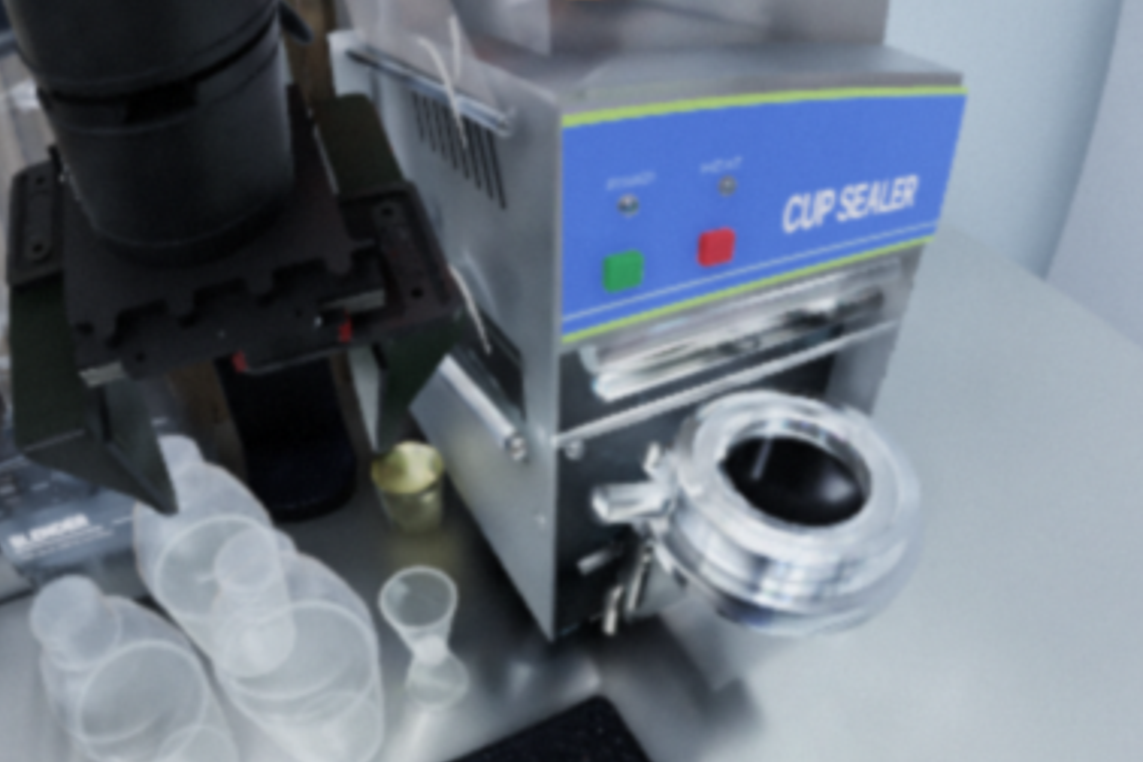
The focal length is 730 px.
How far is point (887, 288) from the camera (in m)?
0.441
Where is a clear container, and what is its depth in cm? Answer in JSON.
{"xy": [279, 627], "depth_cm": 33.7}
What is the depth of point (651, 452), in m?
0.438
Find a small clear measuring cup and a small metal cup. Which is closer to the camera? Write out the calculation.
Small clear measuring cup: at (424, 621), depth ≈ 46.4 cm
Small metal cup: at (415, 509), depth ≈ 56.7 cm
Compare the depths: 46.4 < 56.7
Closer to the camera: small clear measuring cup
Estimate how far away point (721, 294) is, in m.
0.339
